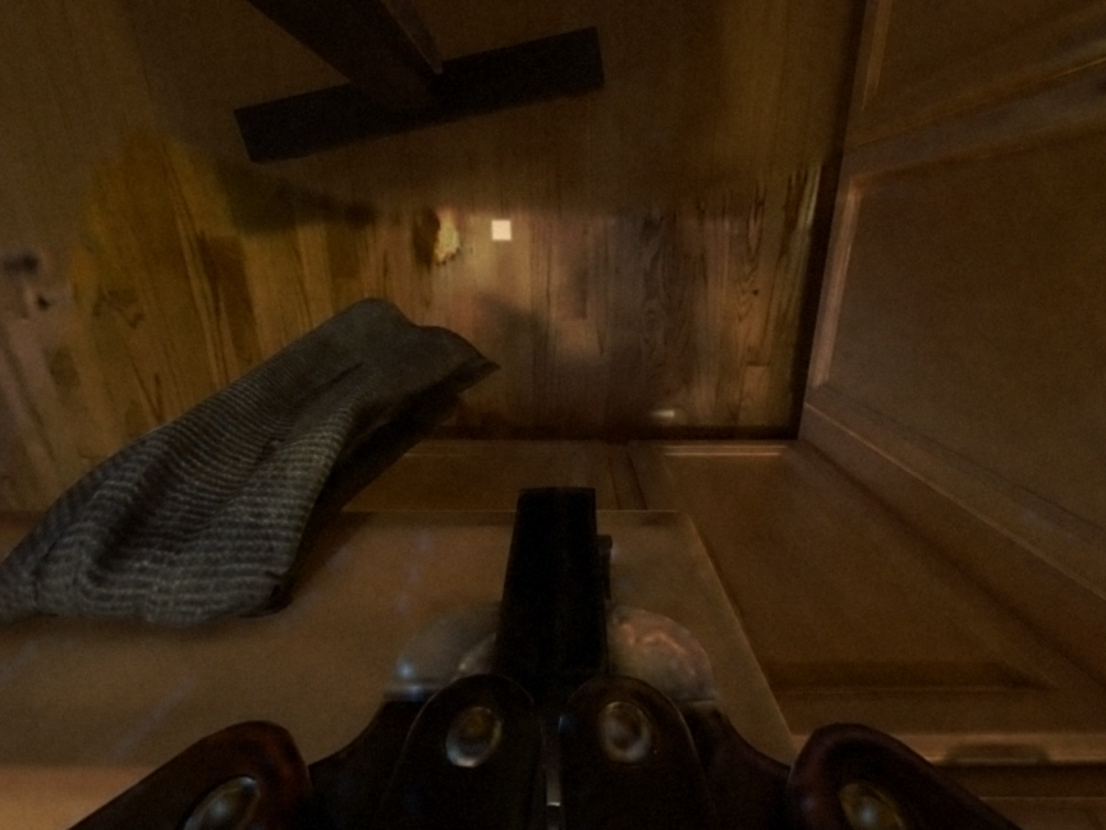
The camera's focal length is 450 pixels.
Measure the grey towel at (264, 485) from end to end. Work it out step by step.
Physical span ≈ 29.7 cm
Edges: (56, 616), (479, 352)
Span in the image = √((479 − 56)² + (616 − 352)²) = 499 px
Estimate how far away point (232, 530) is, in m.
0.16
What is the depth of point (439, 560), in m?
0.19
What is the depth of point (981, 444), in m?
0.49
